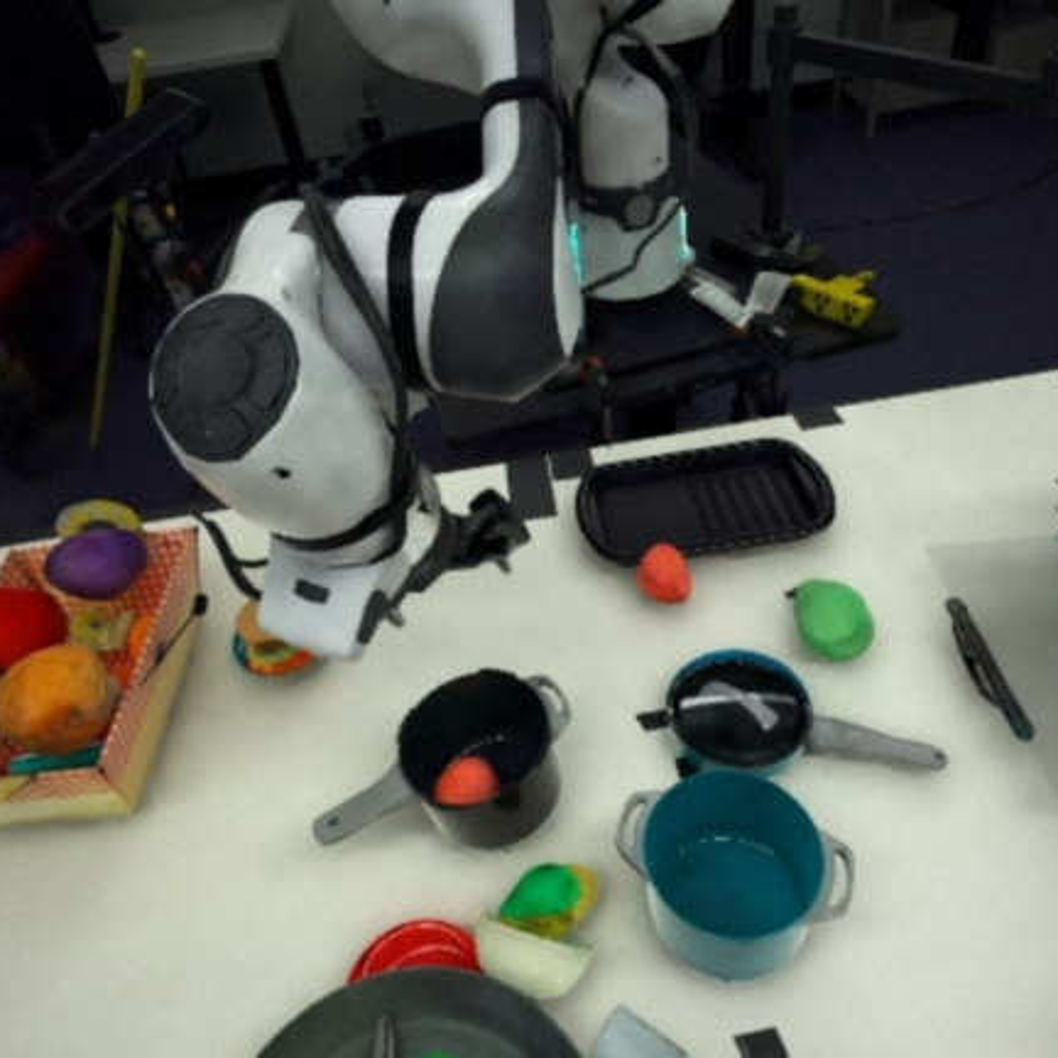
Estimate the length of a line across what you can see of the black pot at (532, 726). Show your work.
Actual size ≈ 10.9 cm
Opposite edges: (441, 832), (443, 683)
Size in the image = √((443 - 441)² + (832 - 683)²) = 149 px
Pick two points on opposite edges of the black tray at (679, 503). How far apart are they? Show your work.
Actual size ≈ 25.8 cm
Opposite edges: (578, 522), (829, 480)
Size in the image = √((829 - 578)² + (522 - 480)²) = 254 px
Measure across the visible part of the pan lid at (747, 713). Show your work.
Actual size ≈ 11.3 cm
Opposite edges: (666, 713), (812, 713)
Size in the image = 812 - 666 = 146 px
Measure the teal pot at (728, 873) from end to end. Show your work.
Actual size ≈ 12.3 cm
Opposite edges: (656, 923), (799, 803)
Size in the image = √((799 - 656)² + (923 - 803)²) = 187 px
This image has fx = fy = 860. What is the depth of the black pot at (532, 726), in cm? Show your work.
Distance from the camera = focal length · actual size / size in the image = 860 · 10.9 / 149 = 62.9 cm
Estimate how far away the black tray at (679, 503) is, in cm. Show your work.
Distance from the camera = focal length · actual size / size in the image = 860 · 25.8 / 254 = 87.4 cm
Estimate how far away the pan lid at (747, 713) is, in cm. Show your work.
Distance from the camera = focal length · actual size / size in the image = 860 · 11.3 / 146 = 66.6 cm
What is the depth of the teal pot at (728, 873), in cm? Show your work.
Distance from the camera = focal length · actual size / size in the image = 860 · 12.3 / 187 = 56.6 cm
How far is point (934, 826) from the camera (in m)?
0.63
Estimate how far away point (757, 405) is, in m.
1.10
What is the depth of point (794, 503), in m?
0.89
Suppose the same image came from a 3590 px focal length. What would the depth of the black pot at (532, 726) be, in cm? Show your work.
Distance from the camera = focal length · actual size / size in the image = 3590 · 10.9 / 149 = 262.6 cm
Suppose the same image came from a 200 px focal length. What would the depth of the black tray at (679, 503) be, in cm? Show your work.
Distance from the camera = focal length · actual size / size in the image = 200 · 25.8 / 254 = 20.3 cm
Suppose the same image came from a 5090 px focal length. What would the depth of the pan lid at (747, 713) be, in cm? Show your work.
Distance from the camera = focal length · actual size / size in the image = 5090 · 11.3 / 146 = 394.0 cm
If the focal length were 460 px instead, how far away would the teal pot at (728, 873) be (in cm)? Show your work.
Distance from the camera = focal length · actual size / size in the image = 460 · 12.3 / 187 = 30.3 cm
